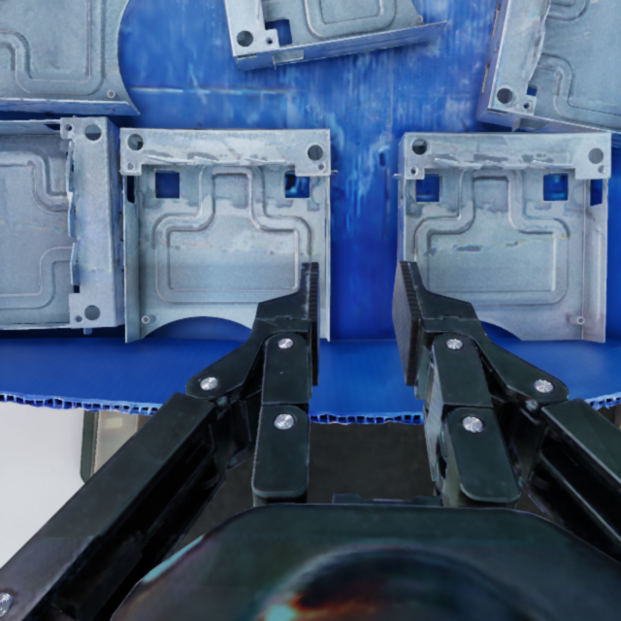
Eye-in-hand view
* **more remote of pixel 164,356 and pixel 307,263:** pixel 164,356
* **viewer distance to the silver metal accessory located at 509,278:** 11.5 in
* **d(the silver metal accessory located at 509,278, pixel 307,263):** 7.0 in
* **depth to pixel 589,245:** 11.2 in
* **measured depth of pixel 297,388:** 4.2 in
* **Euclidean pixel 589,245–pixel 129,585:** 11.3 in
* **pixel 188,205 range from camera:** 11.3 in
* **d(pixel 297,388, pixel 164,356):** 7.0 in
